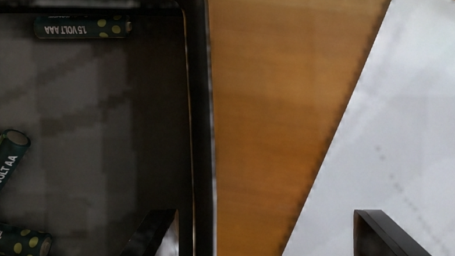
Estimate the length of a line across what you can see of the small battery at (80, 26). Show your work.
True size ≈ 4.5 cm
Edge pixels: (33, 27), (132, 26)
Size in the image = sqrt((132 - 33)^2 + (27 - 26)^2) = 99 px
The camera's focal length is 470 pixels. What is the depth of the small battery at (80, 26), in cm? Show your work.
Distance from the camera = focal length * true size / size in the image = 470 * 4.5 / 99 = 21.4 cm
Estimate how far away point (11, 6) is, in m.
0.224
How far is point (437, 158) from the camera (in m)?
0.214
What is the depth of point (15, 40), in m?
0.229
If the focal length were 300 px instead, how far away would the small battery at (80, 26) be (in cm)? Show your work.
Distance from the camera = focal length * true size / size in the image = 300 * 4.5 / 99 = 13.6 cm
